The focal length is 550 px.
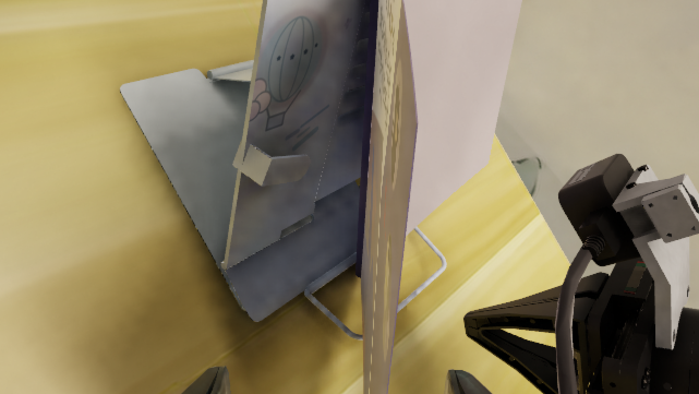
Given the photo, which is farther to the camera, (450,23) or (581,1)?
(581,1)

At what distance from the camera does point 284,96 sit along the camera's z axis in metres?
0.268

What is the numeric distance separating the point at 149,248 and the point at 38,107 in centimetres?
9.5

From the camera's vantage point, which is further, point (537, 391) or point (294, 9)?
point (537, 391)

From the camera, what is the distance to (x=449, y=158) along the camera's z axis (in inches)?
16.80

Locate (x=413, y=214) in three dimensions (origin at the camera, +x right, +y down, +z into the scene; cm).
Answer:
(4.7, 1.3, 41.2)

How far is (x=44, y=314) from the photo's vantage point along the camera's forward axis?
0.831 ft

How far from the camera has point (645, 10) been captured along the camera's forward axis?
20.11 inches

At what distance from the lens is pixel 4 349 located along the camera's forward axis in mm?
239

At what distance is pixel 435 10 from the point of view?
12.55 inches

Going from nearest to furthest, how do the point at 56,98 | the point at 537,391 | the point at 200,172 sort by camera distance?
1. the point at 56,98
2. the point at 200,172
3. the point at 537,391

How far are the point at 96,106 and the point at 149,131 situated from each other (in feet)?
0.105

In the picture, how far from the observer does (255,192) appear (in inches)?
11.58

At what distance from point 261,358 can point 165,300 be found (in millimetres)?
65

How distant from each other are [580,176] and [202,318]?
8.22 inches

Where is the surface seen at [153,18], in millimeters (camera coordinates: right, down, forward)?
(-129, -117, 355)

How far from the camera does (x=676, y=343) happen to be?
25.5 centimetres
